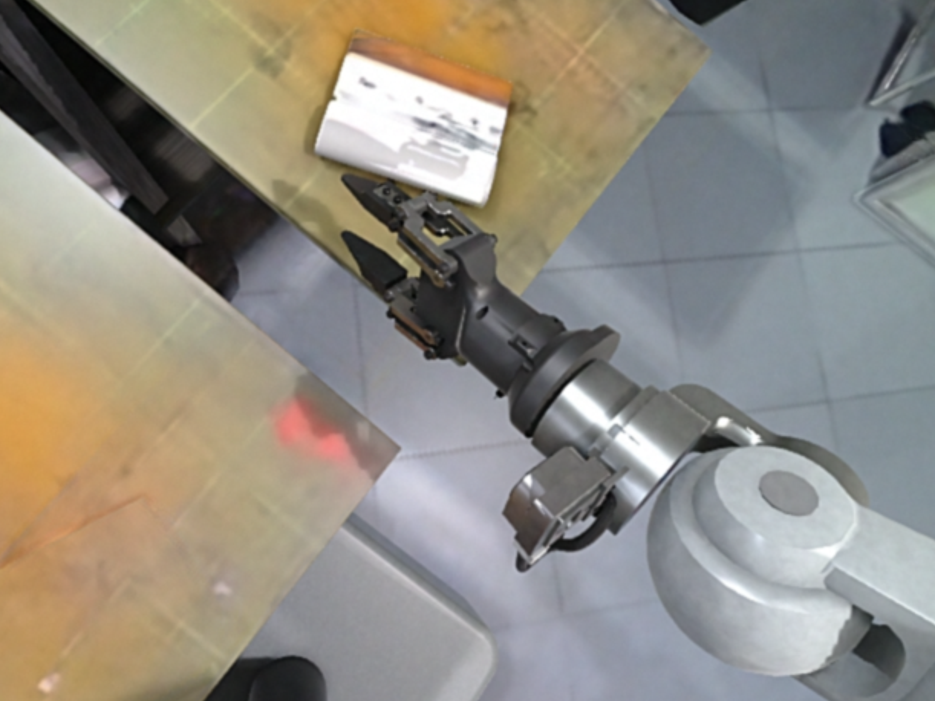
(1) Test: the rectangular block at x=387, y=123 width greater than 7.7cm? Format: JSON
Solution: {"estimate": true}
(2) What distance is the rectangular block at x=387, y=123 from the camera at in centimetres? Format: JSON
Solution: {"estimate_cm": 51.5}
